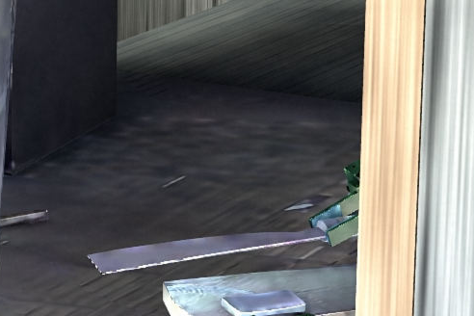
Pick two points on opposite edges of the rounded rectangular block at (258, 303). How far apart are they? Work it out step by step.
Real span ≈ 10.3 cm
Edges: (224, 308), (301, 299)
Span in pixels = √((301 − 224)² + (308 − 299)²) = 78 px
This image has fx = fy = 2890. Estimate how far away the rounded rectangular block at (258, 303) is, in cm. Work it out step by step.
Depth = focal length × real span / span in pixels = 2890 × 10.3 / 78 = 381.6 cm
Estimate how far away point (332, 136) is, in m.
5.242
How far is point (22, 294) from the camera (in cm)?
426.1
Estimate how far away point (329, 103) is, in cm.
548.9
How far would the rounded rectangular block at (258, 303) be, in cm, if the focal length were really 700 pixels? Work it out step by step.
Depth = focal length × real span / span in pixels = 700 × 10.3 / 78 = 92.4 cm
